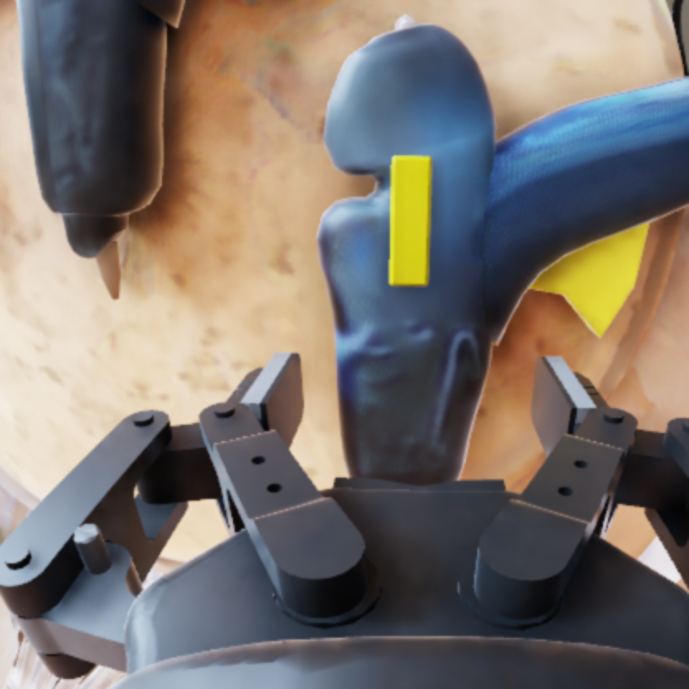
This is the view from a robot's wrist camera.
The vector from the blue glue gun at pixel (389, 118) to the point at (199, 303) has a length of 93 mm.
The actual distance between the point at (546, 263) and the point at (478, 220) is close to 24 mm.
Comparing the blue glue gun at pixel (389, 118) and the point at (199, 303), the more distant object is the point at (199, 303).
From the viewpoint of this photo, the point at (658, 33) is 124 mm away.
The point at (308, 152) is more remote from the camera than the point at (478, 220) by 29 mm.
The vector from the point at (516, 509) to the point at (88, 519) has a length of 70 mm.
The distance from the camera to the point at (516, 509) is 66 mm.
